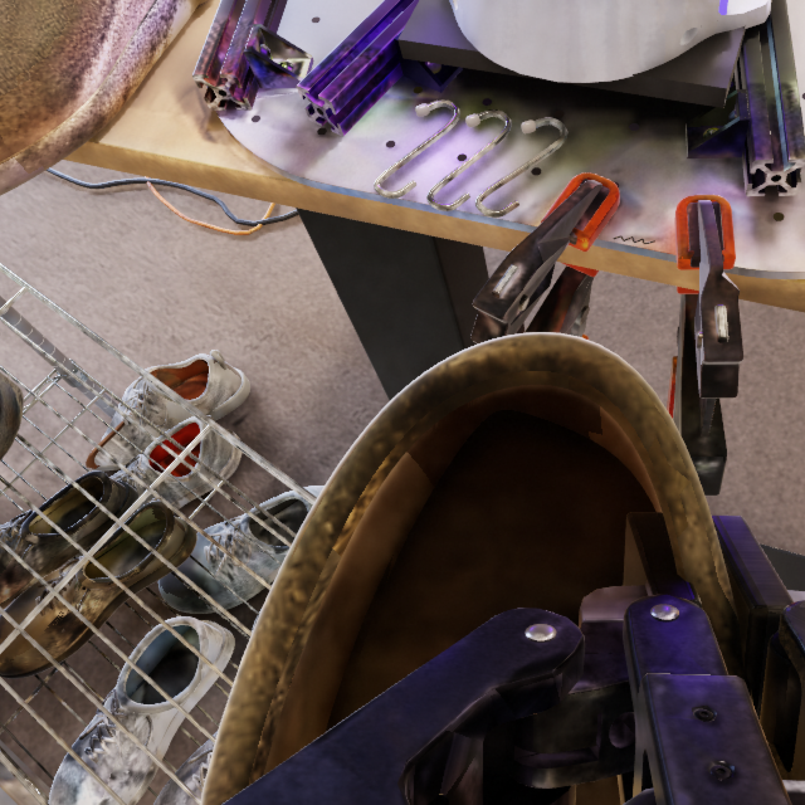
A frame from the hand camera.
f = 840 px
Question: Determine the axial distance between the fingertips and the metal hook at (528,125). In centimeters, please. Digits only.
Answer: 30.1

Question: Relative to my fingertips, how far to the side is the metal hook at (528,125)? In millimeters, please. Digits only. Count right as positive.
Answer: -27

